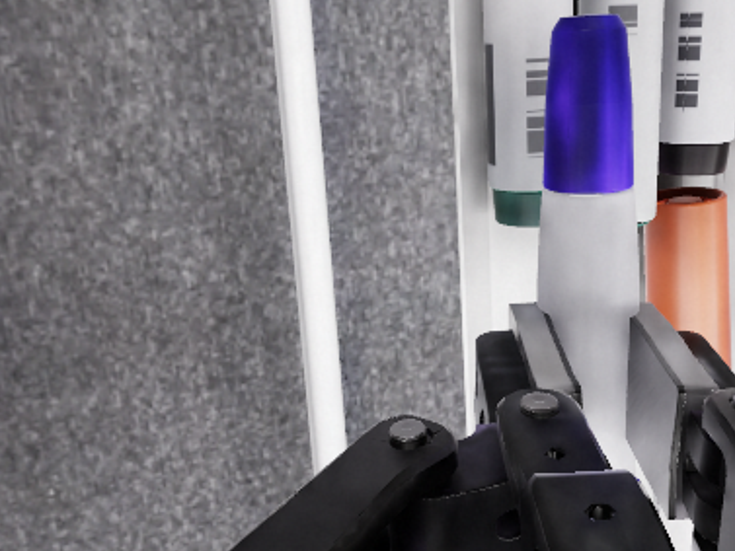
Operator: Which is closer to the camera if you compare the point at 96,546 and the point at 691,158? Reply in plain English.
Robot: Pretty sure it's the point at 691,158.
Operator: Camera-to-point at 414,254 range? Reply in plain English.
Robot: Roughly 102.6 centimeters.
Operator: Estimate the distance between the camera and the point at 654,26. Reply in plain English.
Robot: It's 17.6 centimeters away.
Operator: does the point at 564,67 exceed 29 centimeters in distance from the camera
Robot: No.
Operator: Depth estimate for the point at 303,207, please. Reply in plain English.
Robot: Somewhere near 81.0 centimeters.
Operator: In the actual world, the point at 654,26 is how far from the point at 303,207? Reply in plain English.
Robot: Looks like 64.4 centimeters.
